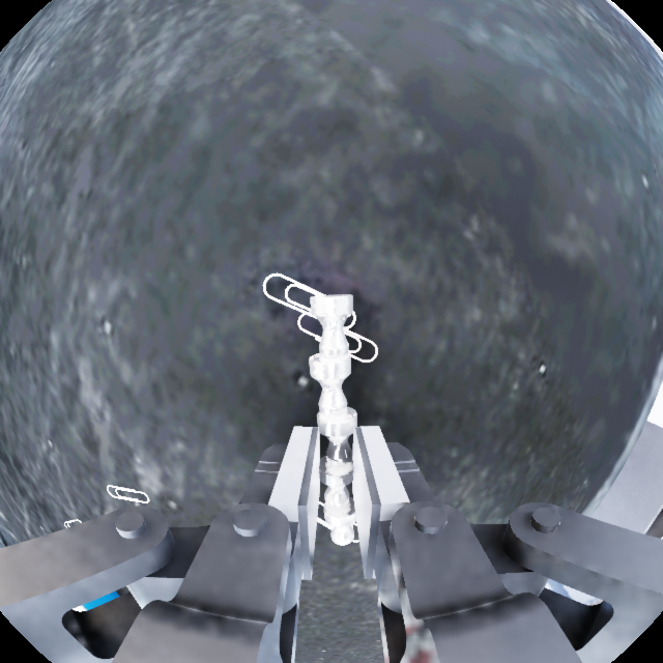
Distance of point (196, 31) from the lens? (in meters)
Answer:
Point (196, 31) is at a depth of 0.079 m.
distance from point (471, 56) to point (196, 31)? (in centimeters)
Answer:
The 3D distance between point (471, 56) and point (196, 31) comes to 12.7 cm.
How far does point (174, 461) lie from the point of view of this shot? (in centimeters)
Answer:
From the viewpoint of this photo, point (174, 461) is 10.1 cm away.
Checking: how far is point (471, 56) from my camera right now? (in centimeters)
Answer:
Measured from the camera, point (471, 56) is 8.1 cm away.
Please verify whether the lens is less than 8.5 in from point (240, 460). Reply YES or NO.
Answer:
YES
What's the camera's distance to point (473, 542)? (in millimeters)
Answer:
From the lens, point (473, 542) is about 31 mm away.
